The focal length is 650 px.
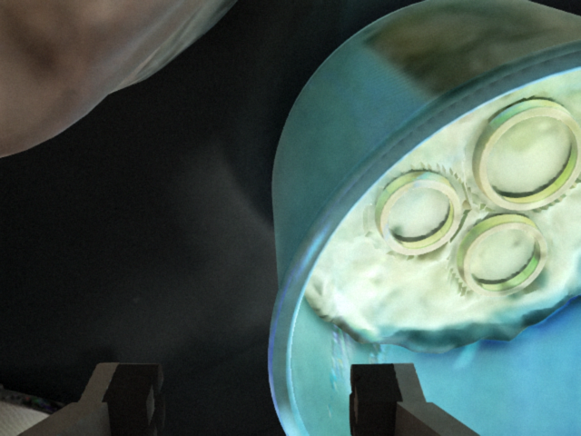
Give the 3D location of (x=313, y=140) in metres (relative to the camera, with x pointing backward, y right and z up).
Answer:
(-0.195, 0.007, 0.023)

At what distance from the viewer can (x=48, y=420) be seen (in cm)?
13.0

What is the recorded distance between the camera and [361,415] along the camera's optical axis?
138mm

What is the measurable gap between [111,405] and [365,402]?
5.4 centimetres

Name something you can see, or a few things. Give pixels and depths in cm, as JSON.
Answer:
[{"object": "large onion ring", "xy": [519, 109], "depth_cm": 22.2}, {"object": "small onion ring", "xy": [387, 205], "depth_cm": 23.2}]

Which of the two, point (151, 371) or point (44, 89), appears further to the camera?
point (151, 371)

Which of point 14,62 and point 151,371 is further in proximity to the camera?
point 151,371

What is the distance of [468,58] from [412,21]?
2.04 inches

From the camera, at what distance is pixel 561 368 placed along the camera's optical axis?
25.8 cm

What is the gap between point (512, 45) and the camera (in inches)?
6.27

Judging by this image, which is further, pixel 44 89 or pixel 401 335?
pixel 401 335

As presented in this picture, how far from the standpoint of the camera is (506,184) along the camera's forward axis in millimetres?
242

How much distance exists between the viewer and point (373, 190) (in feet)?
0.758

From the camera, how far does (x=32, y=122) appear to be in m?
0.091

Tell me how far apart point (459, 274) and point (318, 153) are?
0.337 ft

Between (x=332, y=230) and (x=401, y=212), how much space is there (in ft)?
0.319

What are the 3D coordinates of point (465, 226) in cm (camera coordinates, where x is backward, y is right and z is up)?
(-24.6, 6.6, -0.3)

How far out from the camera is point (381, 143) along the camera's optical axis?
0.471ft
